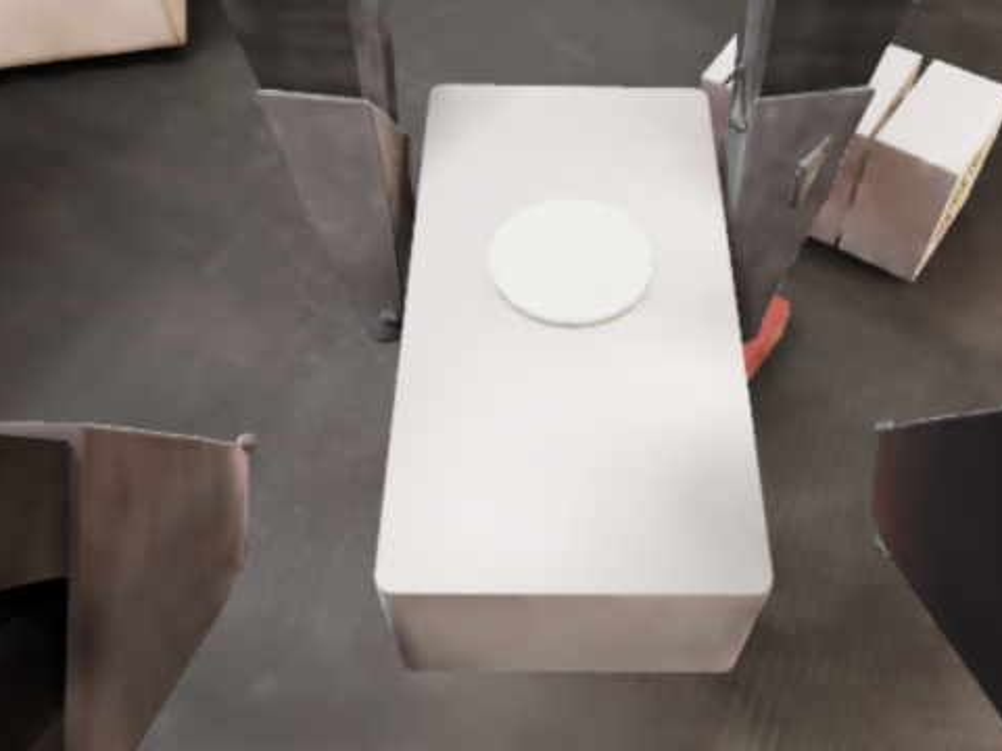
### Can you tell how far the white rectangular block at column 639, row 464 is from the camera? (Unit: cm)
9.3 centimetres

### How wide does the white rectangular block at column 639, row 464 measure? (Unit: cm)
3.5 centimetres

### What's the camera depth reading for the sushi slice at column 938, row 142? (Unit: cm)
22.4 centimetres

